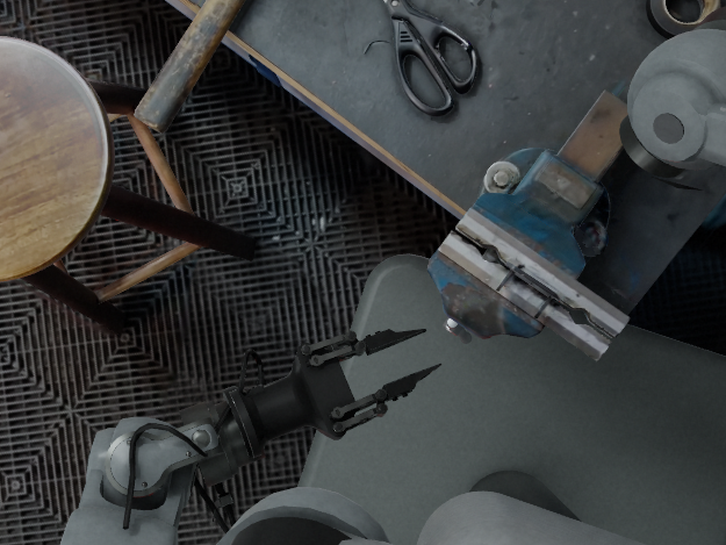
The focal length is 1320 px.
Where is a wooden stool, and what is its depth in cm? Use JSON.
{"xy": [19, 187], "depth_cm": 142.1}
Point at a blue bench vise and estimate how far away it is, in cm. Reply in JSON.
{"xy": [540, 226], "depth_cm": 106.3}
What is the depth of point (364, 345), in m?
1.229
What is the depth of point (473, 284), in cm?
105.8
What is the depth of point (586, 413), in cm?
177.7
